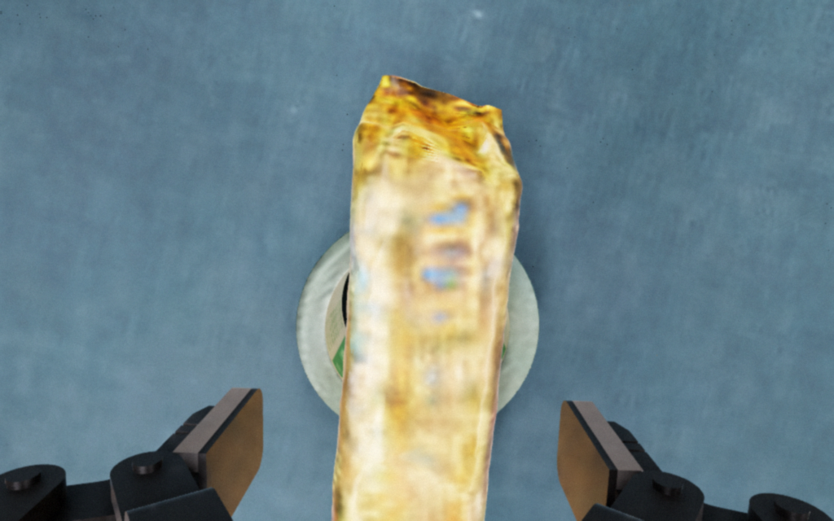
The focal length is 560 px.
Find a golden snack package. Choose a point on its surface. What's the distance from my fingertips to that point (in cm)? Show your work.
Where the fingertips would meet: pixel (410, 424), depth ~ 14.9 cm
Golden snack package: pixel (410, 328), depth ~ 18.0 cm
Forward = object depth - fingertip depth = 18.0 - 14.9 = 3.1 cm
Right of the fingertips ~ 0.0 cm
Down from the fingertips ~ -2.2 cm
Total distance = sqrt(forward**2 + right**2 + down**2) = sqrt(3.1**2 + 0.0**2 + (-2.2)**2) = 3.8 cm
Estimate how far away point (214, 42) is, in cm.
25.6
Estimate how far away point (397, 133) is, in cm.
17.8
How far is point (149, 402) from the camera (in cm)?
28.5
